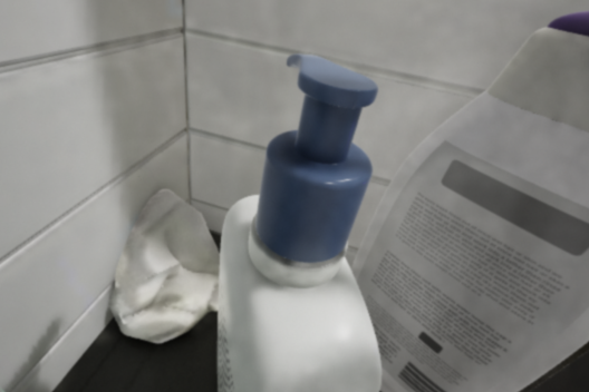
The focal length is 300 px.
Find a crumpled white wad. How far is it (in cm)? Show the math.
Position in the image: (174, 260)
Edge pixels: (157, 342), (183, 200)
Size in the image = √((183 − 157)² + (342 − 200)²) = 144 px
True size ≈ 9.8 cm
Distance from the camera = focal length × true size ÷ size in the image = 300 × 9.8 ÷ 144 = 20.4 cm
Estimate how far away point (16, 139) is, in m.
0.118
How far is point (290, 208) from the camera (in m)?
0.078
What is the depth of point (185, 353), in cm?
20.5
